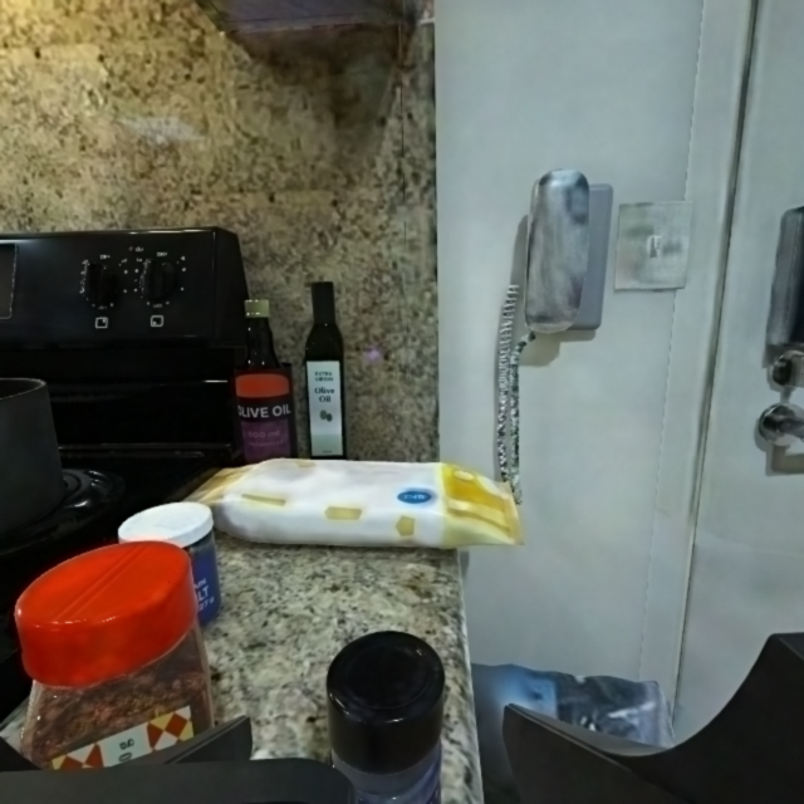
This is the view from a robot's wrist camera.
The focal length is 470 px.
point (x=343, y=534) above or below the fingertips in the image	above
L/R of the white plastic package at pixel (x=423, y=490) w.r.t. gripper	right
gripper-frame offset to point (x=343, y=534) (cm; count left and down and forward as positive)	3, 12, 30
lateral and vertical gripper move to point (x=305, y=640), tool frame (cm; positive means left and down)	6, 14
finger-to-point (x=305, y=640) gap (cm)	23
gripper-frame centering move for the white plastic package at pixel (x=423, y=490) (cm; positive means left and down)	-5, 9
